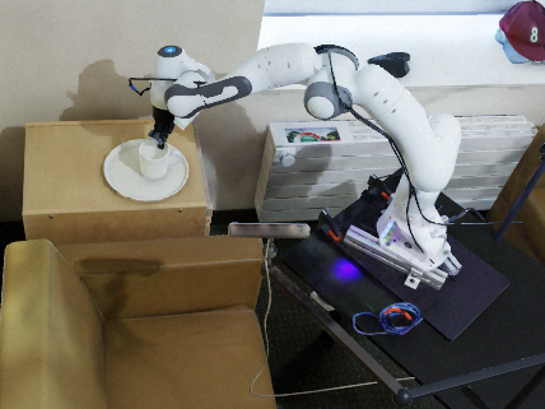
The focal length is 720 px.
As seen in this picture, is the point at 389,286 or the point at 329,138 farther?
the point at 329,138

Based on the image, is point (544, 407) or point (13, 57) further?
point (13, 57)

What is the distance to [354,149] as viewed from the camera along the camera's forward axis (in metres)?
2.683

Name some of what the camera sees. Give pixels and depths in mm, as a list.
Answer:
- light blue cap (508, 49): 2867 mm
- maroon cap (532, 41): 2806 mm
- white mug (155, 170): 2168 mm

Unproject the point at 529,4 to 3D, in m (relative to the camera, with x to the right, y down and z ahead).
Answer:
(0.977, -0.764, 2.796)

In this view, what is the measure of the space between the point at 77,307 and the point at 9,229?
3.426ft

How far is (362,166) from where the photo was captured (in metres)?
2.763

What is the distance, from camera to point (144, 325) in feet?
7.217

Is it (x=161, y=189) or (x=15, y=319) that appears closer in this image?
(x=15, y=319)

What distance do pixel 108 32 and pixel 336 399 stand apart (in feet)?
4.965

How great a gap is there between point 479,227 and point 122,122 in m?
1.192

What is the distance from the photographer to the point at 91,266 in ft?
6.652

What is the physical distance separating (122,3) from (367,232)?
1.015 meters

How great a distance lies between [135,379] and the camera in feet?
6.799

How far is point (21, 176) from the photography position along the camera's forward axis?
8.569 ft

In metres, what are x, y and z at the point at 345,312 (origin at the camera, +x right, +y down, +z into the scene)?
(0.201, 0.298, 2.003)

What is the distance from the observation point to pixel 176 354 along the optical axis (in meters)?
2.140

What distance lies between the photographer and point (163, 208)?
2.150 meters
